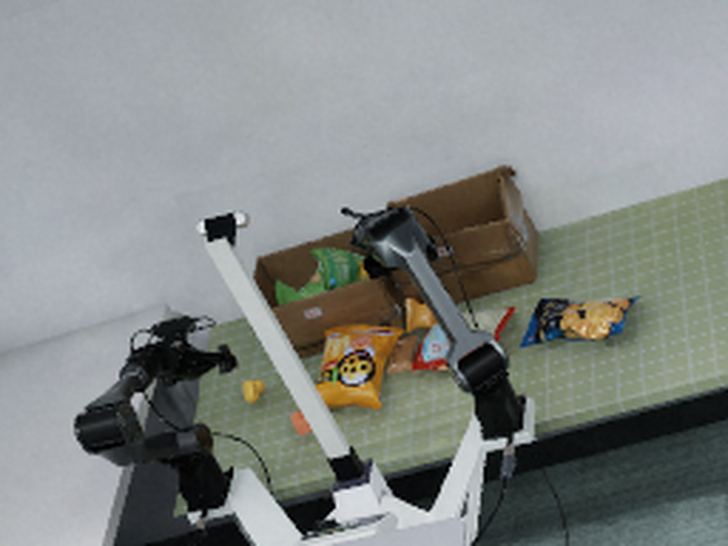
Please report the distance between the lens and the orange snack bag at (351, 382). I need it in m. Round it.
around 3.8 m
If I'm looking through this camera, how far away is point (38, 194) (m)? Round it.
around 4.1 m
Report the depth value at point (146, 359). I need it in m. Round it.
around 3.5 m
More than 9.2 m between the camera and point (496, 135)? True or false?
false
